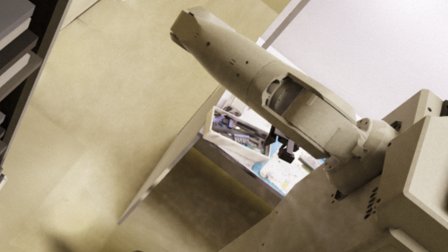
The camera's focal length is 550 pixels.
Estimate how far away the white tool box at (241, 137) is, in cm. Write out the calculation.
Physical size ≈ 23.0 cm
Endpoints: (205, 120), (270, 150)
Size in the image = √((270 - 205)² + (150 - 120)²) = 72 px
Depth = focal length · physical size / size in the image = 550 · 23.0 / 72 = 175.7 cm
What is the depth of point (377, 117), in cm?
211.3
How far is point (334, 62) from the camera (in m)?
2.036
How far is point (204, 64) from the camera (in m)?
1.188
